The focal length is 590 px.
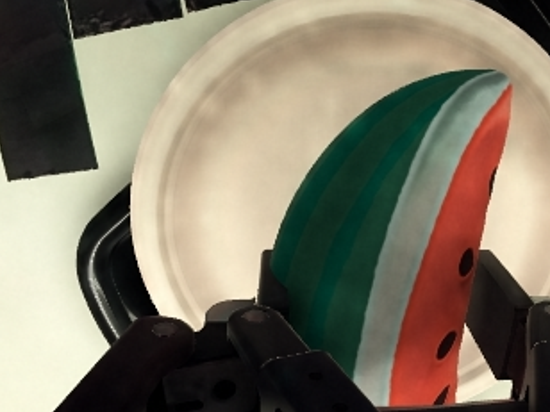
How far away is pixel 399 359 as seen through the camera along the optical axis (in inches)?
5.16

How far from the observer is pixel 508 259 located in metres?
0.219

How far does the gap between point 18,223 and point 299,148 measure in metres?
0.149

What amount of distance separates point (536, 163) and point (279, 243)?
112 millimetres

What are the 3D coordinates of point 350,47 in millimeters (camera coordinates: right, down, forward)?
(26, -53, 192)

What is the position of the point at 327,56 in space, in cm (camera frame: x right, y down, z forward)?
(1.8, -5.1, 19.5)

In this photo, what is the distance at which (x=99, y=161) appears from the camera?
0.254m

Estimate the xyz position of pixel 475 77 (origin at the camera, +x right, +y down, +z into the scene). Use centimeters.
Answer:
(4.9, -3.1, 13.6)

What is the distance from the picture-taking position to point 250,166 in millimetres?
213

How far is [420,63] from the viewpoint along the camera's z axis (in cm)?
19.4

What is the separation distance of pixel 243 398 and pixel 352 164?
5.7cm

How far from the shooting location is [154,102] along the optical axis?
242mm

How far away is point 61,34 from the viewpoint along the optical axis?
23.8 centimetres

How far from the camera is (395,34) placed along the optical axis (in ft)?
0.610

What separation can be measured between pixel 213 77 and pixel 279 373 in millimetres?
119

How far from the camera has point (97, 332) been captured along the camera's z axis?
11.14 inches

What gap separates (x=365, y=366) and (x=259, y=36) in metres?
0.108
